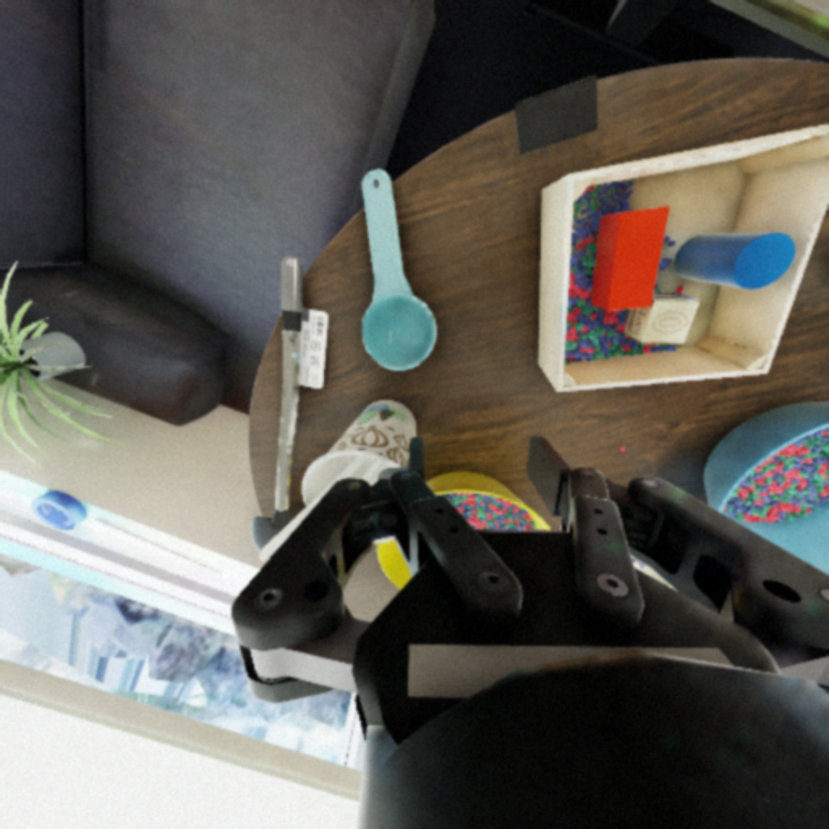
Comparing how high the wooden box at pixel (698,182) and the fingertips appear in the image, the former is higher.
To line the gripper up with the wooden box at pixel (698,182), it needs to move 6.1 in to the right.
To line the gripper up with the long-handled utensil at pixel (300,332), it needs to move 5.3 in to the left.
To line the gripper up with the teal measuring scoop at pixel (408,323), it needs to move 1.5 in to the left.
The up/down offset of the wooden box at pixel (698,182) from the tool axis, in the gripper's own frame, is 5.8 in up.
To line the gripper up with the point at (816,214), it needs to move 7.2 in to the right.
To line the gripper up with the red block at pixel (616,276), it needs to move 4.0 in to the right.
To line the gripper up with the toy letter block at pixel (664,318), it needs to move 5.5 in to the right.
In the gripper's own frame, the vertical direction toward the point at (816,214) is up.
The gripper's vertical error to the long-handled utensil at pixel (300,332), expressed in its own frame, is 1.8 in up.
